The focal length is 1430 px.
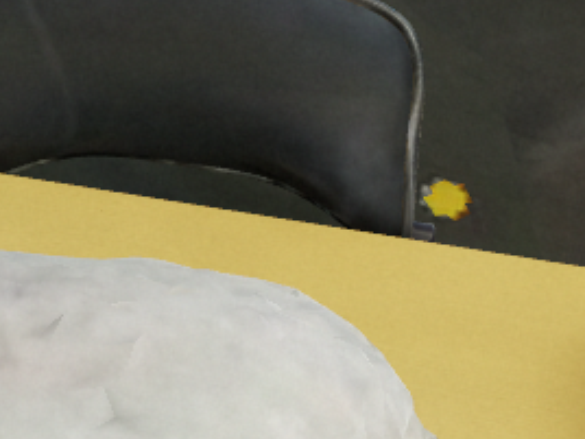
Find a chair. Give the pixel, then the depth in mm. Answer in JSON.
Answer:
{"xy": [55, 77], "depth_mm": 1413}

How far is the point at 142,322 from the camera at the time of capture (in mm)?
824

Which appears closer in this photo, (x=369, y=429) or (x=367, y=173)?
(x=369, y=429)

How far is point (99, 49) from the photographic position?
139.9cm

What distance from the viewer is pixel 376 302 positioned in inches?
52.72

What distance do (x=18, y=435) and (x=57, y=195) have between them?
0.63 m

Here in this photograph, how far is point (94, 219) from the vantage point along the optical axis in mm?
1374

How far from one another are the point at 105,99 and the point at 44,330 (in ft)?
2.10

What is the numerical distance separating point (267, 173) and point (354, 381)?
27.95 inches

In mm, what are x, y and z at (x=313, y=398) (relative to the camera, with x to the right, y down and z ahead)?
(12, 101, 811)

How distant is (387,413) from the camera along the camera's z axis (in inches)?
33.23

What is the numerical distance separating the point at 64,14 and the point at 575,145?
1.58m

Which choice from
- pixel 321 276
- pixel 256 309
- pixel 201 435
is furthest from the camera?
pixel 321 276

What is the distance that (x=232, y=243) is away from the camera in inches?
53.86

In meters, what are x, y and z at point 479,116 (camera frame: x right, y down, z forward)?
(0.366, -0.202, 2.792)

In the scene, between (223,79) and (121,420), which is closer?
(121,420)

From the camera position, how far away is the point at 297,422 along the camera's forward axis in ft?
2.63

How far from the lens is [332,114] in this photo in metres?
1.39
